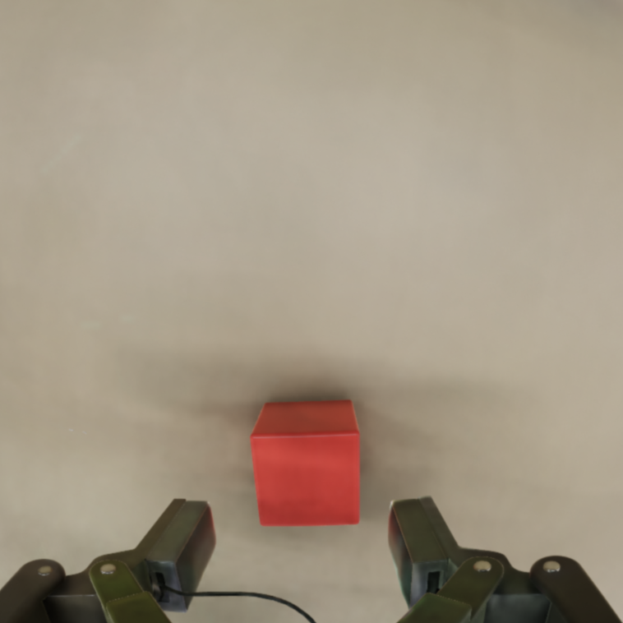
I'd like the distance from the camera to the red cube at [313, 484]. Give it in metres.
It's about 0.187 m away.
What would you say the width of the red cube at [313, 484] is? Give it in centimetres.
Probably around 4.8 cm.
